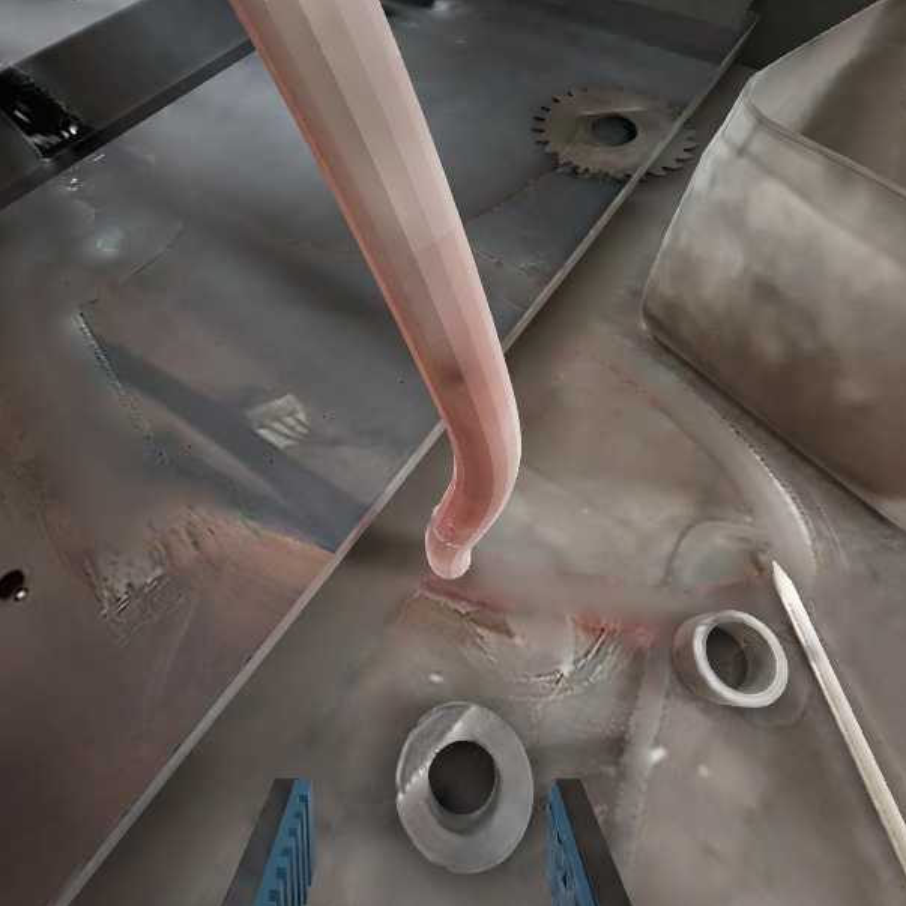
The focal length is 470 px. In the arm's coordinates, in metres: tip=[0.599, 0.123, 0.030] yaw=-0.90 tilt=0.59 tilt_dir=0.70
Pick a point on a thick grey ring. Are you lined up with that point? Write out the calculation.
Thick grey ring: at (499, 833)
Spot straight below the gripper: (432, 778)
Offset right in the picture ≈ 0.020 m
Offset up in the picture ≈ -0.010 m
Picture right, in the arm's axes = (cos(yaw), sin(yaw)) = (cos(-0.90), sin(-0.90)) = (0.622, -0.783)
Picture up, in the arm's axes = (-sin(yaw), cos(yaw)) = (0.783, 0.622)
Move = offset right × picture right + offset up × picture up = 0.020 × (0.622, -0.783) + (-0.010) × (0.783, 0.622) = (0.005, -0.022) m
Goal = tip + move = (0.599, 0.123) + (0.005, -0.022) = (0.604, 0.101) m
Distance to move = √(0.005² + (-0.022)²) = 0.023 m
Lined up (within 0.02 m)? 0.023 ≥ 0.02, so no
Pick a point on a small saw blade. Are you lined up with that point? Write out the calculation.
Small saw blade: at (570, 134)
Spot straight below the gripper: (432, 778)
Offset right in the picture ≈ 0.092 m
Offset up in the picture ≈ 0.349 m
Picture right, in the arm's axes = (cos(yaw), sin(yaw)) = (cos(-0.90), sin(-0.90)) = (0.622, -0.783)
Picture up, in the arm's axes = (-sin(yaw), cos(yaw)) = (0.783, 0.622)
Move = offset right × picture right + offset up × picture up = 0.092 × (0.622, -0.783) + 0.349 × (0.783, 0.622) = (0.330, 0.145) m
Goal = tip + move = (0.599, 0.123) + (0.330, 0.145) = (0.929, 0.268) m
Distance to move = √(0.330² + 0.145²) = 0.360 m
Lined up (within 0.02 m)? 0.360 ≥ 0.02, so no
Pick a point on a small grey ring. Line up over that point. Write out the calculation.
Small grey ring: at (773, 681)
Spot straight below the gripper: (432, 778)
Offset right in the picture ≈ 0.115 m
Offset up in the picture ≈ 0.030 m
Picture right, in the arm's axes = (cos(yaw), sin(yaw)) = (cos(-0.90), sin(-0.90)) = (0.622, -0.783)
Picture up, in the arm's axes = (-sin(yaw), cos(yaw)) = (0.783, 0.622)
Move = offset right × picture right + offset up × picture up = 0.115 × (0.622, -0.783) + 0.030 × (0.783, 0.622) = (0.095, -0.071) m
Goal = tip + move = (0.599, 0.123) + (0.095, -0.071) = (0.694, 0.052) m
Distance to move = √(0.095² + (-0.071)²) = 0.119 m
Lined up before moving (within 0.02 m)? 0.119 ≥ 0.02, so no
